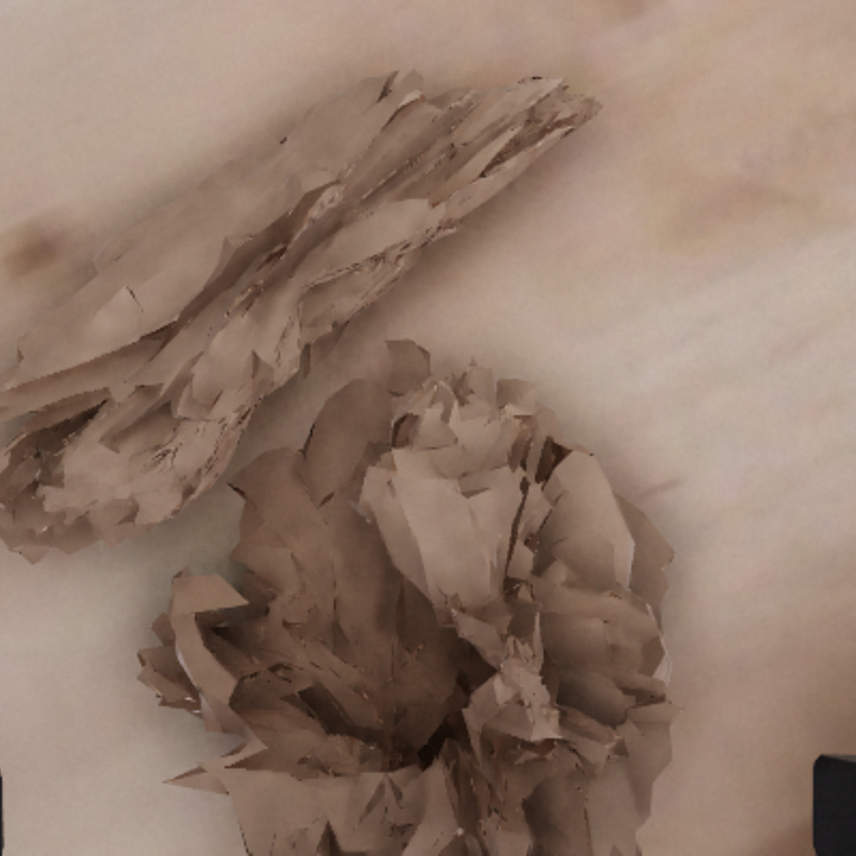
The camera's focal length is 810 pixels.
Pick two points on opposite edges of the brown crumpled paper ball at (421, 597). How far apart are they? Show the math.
Physical span: about 6.6 cm
Edge pixels: (171, 597), (662, 597)
Span in the image = 662 - 171 = 491 px
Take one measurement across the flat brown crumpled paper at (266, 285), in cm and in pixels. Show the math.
Physical span: about 2.9 cm
Edge pixels: (180, 197), (330, 352)
Span in the image = sqrt((330 - 180)^2 + (352 - 197)^2) = 216 px
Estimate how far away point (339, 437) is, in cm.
12.0
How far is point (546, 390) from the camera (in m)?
0.122
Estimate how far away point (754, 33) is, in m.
0.118
